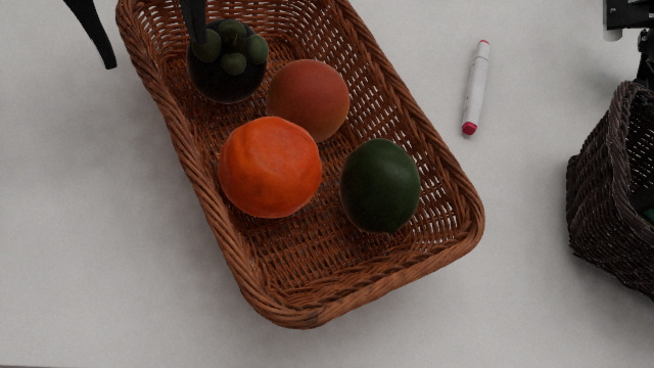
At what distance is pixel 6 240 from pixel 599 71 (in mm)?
721

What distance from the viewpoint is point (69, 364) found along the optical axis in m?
0.31

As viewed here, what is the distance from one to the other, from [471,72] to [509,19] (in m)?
0.16

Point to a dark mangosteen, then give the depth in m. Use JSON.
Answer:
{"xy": [230, 59], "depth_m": 0.385}

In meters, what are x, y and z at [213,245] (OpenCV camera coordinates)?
(-0.084, 0.046, 0.386)

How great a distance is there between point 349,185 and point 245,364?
5.62 inches

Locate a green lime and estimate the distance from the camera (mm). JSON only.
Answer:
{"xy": [386, 190], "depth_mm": 366}

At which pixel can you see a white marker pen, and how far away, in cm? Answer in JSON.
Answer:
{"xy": [481, 62], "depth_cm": 60.0}

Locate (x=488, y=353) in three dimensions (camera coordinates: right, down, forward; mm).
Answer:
(131, 137, 424)

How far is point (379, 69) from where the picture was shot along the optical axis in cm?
44.3

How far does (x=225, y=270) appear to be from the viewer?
0.38 meters

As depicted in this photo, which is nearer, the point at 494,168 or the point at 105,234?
the point at 105,234

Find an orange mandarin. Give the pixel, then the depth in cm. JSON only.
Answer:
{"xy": [283, 150], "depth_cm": 35.7}

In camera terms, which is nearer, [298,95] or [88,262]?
[88,262]

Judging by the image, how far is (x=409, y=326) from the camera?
1.346 ft

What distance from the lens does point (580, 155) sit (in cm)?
56.1

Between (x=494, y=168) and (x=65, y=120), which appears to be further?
(x=494, y=168)

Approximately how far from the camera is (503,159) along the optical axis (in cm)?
55.2

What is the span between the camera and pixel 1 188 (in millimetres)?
352

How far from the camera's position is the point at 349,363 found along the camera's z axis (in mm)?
377

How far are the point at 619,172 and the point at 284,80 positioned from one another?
0.29 metres
